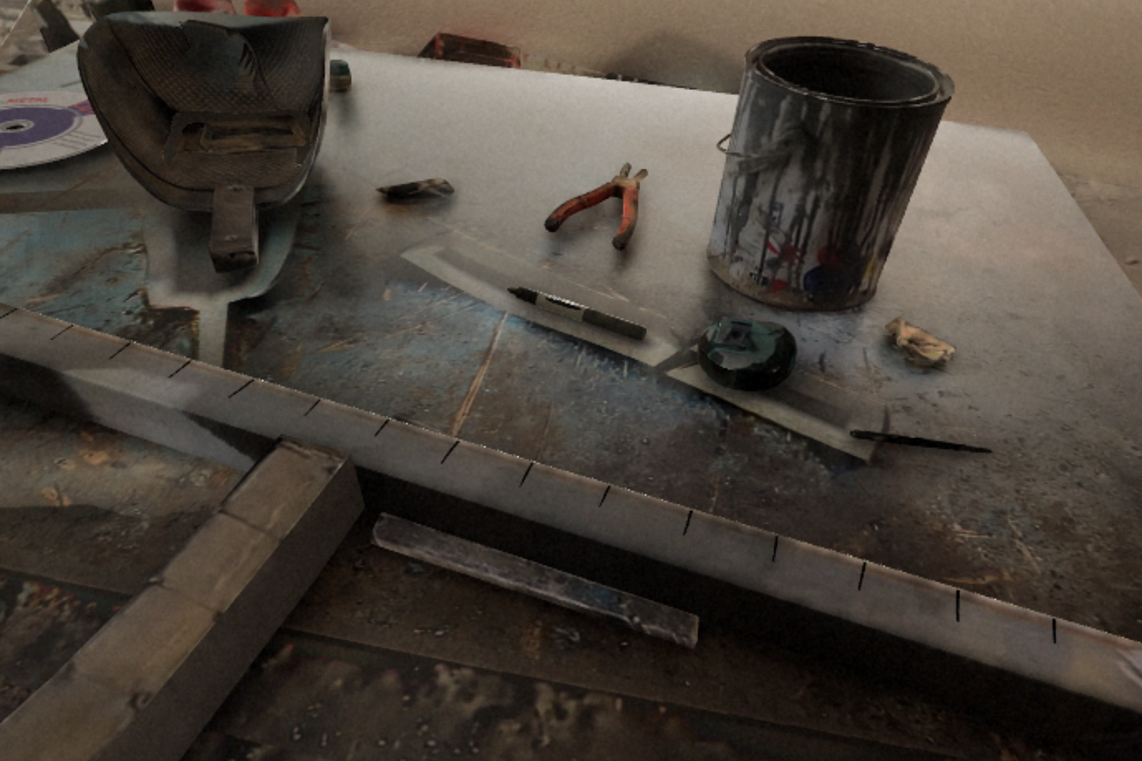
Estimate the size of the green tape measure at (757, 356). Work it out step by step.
True size ≈ 8.1 cm
Opposite edges: (698, 350), (795, 360)
Size in pixels = √((795 − 698)² + (360 − 350)²) = 98 px
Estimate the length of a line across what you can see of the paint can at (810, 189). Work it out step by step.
True size ≈ 25.8 cm
Opposite edges: (772, 304), (860, 41)
Size in pixels = √((860 − 772)² + (304 − 41)²) = 277 px
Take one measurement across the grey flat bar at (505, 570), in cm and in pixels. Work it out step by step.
True size ≈ 21.4 cm
Opposite edges: (374, 527), (697, 633)
Size in pixels = √((697 − 374)² + (633 − 527)²) = 340 px
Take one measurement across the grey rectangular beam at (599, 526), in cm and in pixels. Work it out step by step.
True size ≈ 6.0 cm
Opposite edges: (583, 578), (613, 486)
Size in pixels = √((613 − 583)² + (578 − 486)²) = 97 px
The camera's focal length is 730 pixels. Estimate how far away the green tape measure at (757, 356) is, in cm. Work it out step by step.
Distance = focal length × true size ÷ size in pixels = 730 × 8.1 ÷ 98 = 60.3 cm
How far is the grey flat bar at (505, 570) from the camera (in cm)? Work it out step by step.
Distance = focal length × true size ÷ size in pixels = 730 × 21.4 ÷ 340 = 45.9 cm
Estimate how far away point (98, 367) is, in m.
0.505
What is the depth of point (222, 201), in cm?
72.3
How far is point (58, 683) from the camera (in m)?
0.334
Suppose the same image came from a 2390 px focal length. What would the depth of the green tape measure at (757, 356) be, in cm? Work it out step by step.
Distance = focal length × true size ÷ size in pixels = 2390 × 8.1 ÷ 98 = 197.5 cm
